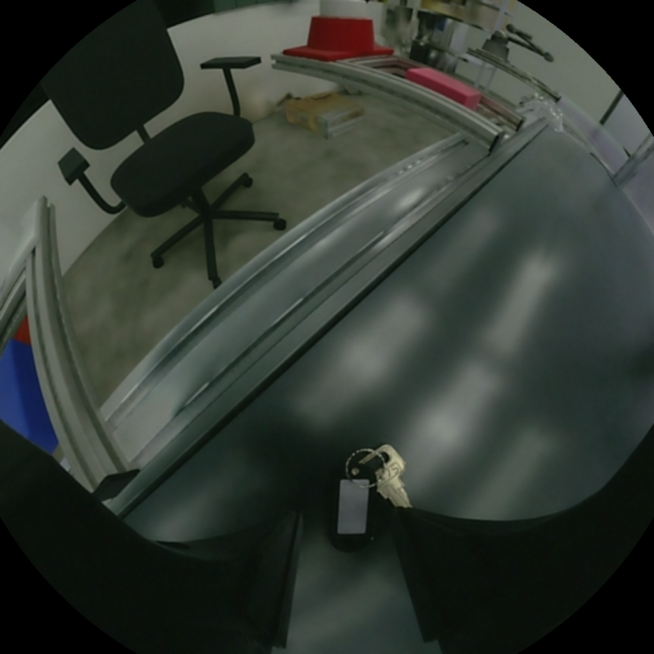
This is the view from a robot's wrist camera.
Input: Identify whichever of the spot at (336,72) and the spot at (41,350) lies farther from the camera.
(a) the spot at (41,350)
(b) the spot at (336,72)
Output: (b) the spot at (336,72)
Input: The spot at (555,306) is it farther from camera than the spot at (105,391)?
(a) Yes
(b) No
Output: (b) No
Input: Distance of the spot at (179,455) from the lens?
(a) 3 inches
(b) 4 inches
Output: (b) 4 inches
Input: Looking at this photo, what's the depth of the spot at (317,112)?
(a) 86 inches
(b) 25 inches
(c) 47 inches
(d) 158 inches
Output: (c) 47 inches
